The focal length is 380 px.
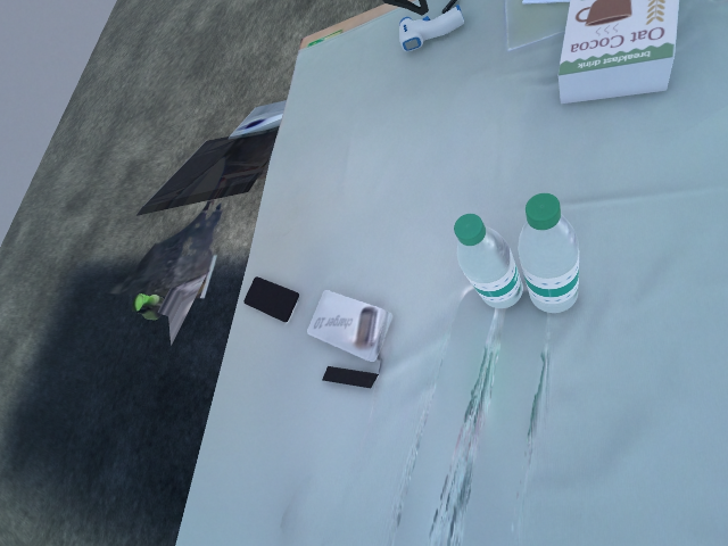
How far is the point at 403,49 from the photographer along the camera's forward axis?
851 mm

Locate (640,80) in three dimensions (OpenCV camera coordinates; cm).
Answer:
(40.6, -28.3, 55.7)

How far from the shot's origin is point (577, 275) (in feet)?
1.495

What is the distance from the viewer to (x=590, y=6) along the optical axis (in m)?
0.596

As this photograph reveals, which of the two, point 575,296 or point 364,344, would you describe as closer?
point 575,296

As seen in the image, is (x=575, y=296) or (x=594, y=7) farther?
(x=594, y=7)

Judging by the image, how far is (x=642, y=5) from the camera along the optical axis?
0.555 meters

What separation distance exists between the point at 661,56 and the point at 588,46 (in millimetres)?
99

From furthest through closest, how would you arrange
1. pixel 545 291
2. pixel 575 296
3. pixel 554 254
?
pixel 575 296, pixel 545 291, pixel 554 254

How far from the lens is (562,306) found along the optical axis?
0.508 m

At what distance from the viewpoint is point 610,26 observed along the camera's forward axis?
56.8cm

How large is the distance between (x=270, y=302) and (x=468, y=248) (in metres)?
0.502

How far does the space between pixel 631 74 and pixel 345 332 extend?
586mm

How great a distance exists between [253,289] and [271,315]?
9.1cm

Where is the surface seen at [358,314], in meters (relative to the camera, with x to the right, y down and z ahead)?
(-0.009, 0.072, 0.660)

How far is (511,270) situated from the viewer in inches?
18.34

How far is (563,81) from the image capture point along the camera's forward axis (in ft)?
1.947
